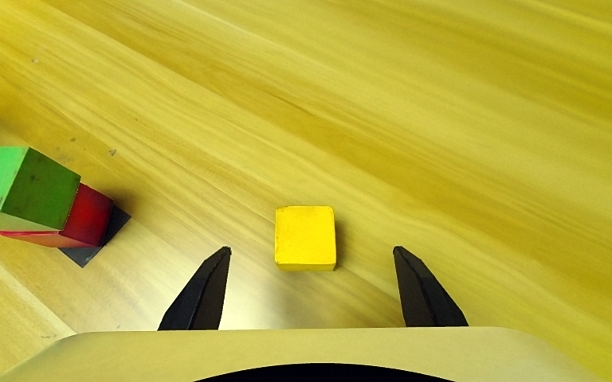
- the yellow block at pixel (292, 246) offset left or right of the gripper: 0.4 in left
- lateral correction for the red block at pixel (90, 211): left
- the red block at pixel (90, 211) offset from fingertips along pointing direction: 2.4 in
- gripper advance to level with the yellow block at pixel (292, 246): 1.0 in
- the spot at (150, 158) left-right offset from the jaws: 5.5 in left
